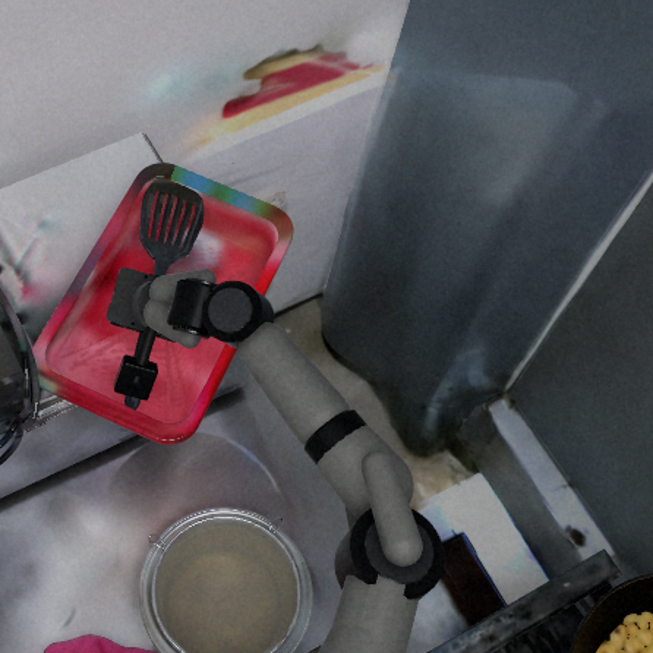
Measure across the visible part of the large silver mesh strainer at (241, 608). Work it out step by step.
Physical span: about 19.3 cm
Edges: (153, 613), (299, 605)
Span in pixels = sqrt((299 - 153)^2 + (613 - 605)^2) = 146 px
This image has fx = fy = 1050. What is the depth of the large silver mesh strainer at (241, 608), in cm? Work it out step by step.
Depth = focal length * physical span / span in pixels = 1050 * 19.3 / 146 = 138.8 cm
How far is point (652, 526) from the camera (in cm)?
202.2
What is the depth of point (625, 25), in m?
1.442
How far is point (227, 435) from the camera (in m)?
1.597
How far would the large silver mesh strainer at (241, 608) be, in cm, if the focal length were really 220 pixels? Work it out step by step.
Depth = focal length * physical span / span in pixels = 220 * 19.3 / 146 = 29.1 cm
